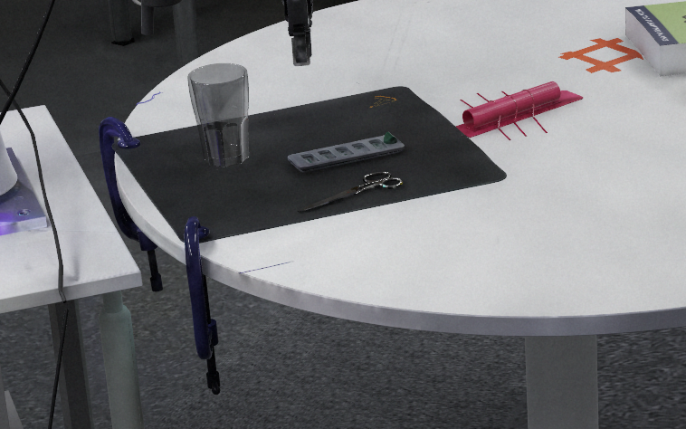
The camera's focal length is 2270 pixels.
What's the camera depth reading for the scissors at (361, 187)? roughly 9.4 feet
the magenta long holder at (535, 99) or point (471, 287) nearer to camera point (471, 287)
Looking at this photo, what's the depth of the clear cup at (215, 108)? roughly 9.6 feet
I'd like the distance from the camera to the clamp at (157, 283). roughly 10.2 feet
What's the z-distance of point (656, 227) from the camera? roughly 8.9 feet
